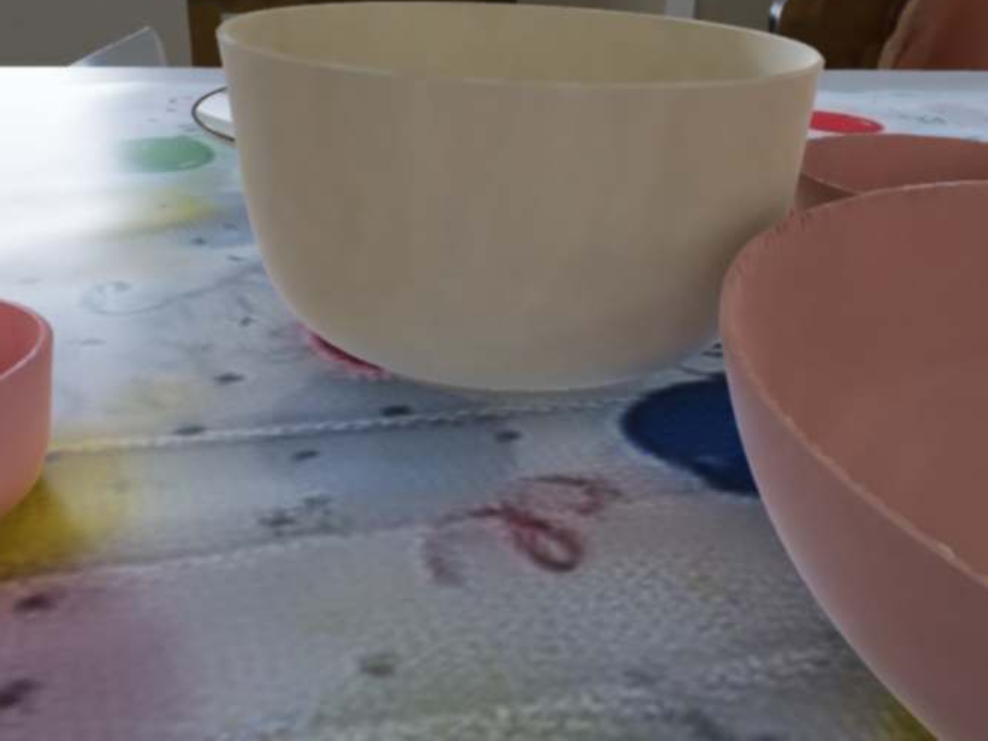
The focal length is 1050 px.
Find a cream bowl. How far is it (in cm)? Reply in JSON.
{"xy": [427, 122], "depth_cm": 14.5}
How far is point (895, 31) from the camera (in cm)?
102.6
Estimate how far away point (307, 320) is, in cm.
17.7
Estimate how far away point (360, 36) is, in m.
0.224
